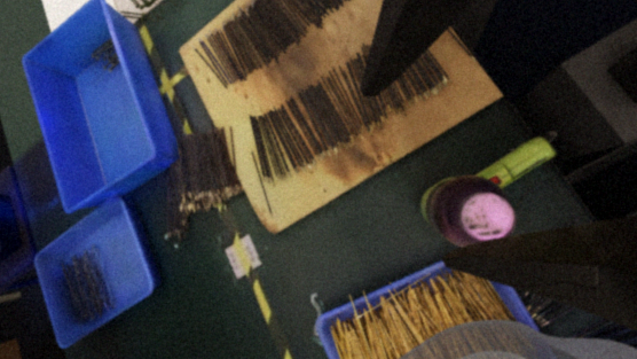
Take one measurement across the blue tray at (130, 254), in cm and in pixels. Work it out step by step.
Real span ~ 21.9 cm
Edge pixels: (67, 229), (120, 313)
Span in pixels = sqrt((120 - 67)**2 + (313 - 229)**2) = 99 px
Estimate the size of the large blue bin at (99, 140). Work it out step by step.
Real span ~ 39.8 cm
Edge pixels: (68, 18), (126, 193)
Span in pixels = sqrt((126 - 68)**2 + (193 - 18)**2) = 184 px
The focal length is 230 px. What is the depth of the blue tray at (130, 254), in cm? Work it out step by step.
Distance = focal length * real span / span in pixels = 230 * 21.9 / 99 = 50.9 cm
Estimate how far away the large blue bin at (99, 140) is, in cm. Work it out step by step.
Distance = focal length * real span / span in pixels = 230 * 39.8 / 184 = 49.8 cm
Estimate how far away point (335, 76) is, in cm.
40.5
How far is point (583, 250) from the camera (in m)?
0.063
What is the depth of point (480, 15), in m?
0.574
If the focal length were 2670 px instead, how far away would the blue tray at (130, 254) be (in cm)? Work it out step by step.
Distance = focal length * real span / span in pixels = 2670 * 21.9 / 99 = 590.6 cm
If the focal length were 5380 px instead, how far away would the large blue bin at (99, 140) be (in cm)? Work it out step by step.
Distance = focal length * real span / span in pixels = 5380 * 39.8 / 184 = 1163.7 cm
